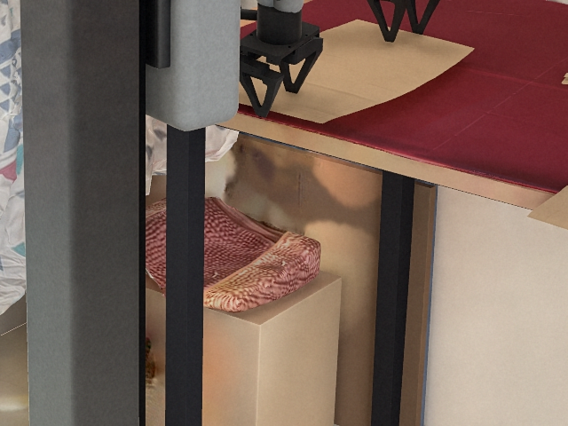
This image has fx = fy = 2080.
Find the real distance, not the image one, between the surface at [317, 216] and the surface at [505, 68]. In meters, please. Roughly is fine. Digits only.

0.8

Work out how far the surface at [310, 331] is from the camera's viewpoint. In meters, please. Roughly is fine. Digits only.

3.6

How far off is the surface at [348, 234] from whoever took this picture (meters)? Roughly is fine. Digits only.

3.6

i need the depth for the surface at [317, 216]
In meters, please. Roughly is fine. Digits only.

3.6

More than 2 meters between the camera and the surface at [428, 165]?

Yes

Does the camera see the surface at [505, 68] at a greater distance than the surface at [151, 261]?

No

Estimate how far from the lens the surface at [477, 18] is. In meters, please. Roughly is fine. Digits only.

3.2

